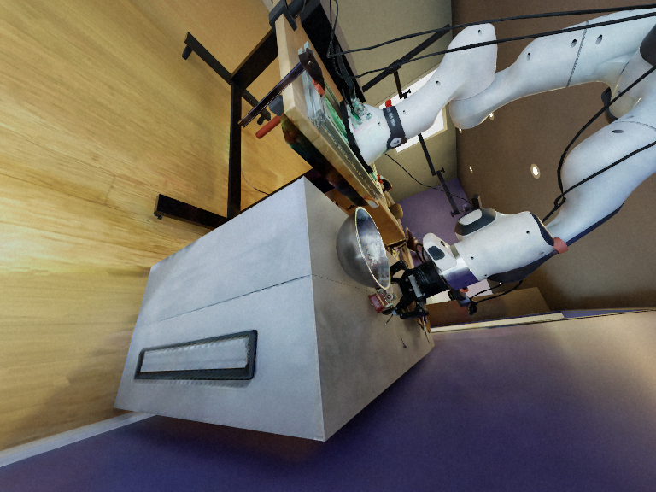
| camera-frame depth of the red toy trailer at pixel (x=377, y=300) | 519mm |
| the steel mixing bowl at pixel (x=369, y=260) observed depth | 541mm |
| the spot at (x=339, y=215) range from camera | 544mm |
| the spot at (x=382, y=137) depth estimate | 636mm |
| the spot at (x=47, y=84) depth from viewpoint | 692mm |
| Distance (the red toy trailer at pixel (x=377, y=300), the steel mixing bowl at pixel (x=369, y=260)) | 106mm |
